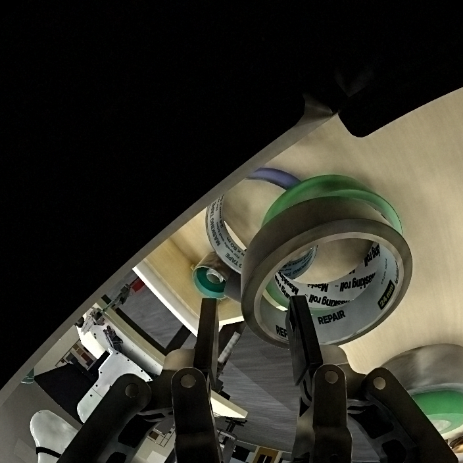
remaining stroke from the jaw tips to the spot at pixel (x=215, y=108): 2.7 centimeters.
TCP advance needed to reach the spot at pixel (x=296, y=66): 1.3 centimeters.
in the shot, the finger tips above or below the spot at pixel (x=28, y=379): Above.
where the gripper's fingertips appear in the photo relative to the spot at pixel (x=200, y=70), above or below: Below.
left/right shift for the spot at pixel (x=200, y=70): Left 2.7 centimeters.
